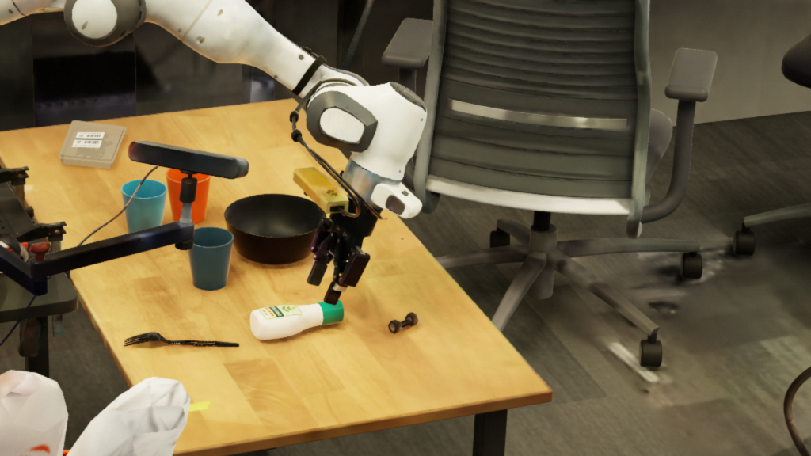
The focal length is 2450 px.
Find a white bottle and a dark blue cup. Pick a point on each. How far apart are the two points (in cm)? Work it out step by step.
White bottle: pixel (298, 319), depth ≈ 382.1 cm
Dark blue cup: pixel (215, 242), depth ≈ 399.9 cm
Offset across the image ≈ 18.7 cm
Depth offset = 399.9 - 382.1 = 17.8 cm
Total distance = sqrt(offset across the image^2 + depth offset^2) = sqrt(18.7^2 + 17.8^2) = 25.8 cm
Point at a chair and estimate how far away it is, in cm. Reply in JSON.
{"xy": [516, 123], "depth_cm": 506.1}
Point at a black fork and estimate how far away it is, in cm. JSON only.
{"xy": [152, 334], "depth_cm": 379.3}
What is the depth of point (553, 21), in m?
4.908
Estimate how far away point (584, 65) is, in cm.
497.5
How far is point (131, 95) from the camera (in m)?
5.628
